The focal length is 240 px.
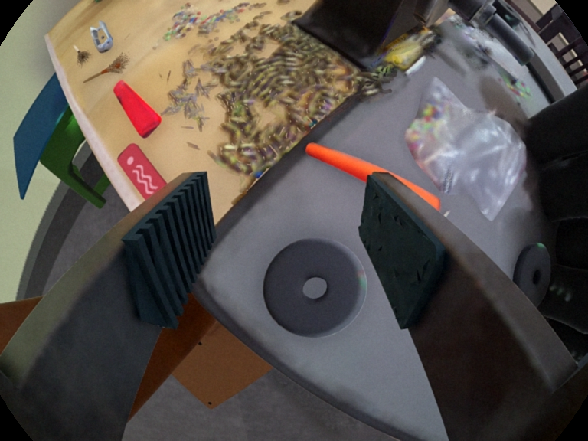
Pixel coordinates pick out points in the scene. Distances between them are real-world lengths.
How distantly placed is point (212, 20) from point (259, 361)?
2.330ft

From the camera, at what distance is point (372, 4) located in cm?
12.1

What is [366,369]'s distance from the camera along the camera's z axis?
143 mm

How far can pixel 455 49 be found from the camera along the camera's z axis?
164 mm

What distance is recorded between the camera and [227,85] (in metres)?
0.159

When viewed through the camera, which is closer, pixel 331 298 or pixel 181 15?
pixel 331 298

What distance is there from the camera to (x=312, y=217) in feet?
0.495

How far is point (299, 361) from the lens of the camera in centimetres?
14.3

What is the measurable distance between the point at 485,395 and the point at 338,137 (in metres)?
0.160

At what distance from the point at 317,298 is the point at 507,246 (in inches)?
6.92

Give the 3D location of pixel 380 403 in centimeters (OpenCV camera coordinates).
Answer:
(7.0, 14.7, 14.0)

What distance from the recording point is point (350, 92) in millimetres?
158

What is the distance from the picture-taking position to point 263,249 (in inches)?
5.88

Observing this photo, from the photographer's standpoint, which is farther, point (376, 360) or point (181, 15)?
point (181, 15)

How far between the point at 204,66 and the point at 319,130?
11.7 centimetres

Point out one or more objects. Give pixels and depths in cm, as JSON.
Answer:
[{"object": "blue board", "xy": [48, 122], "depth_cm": 39.2}, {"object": "black foam disc", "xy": [305, 257], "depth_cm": 13.5}]

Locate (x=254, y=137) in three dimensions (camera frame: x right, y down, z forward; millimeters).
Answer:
(-28, -58, 156)
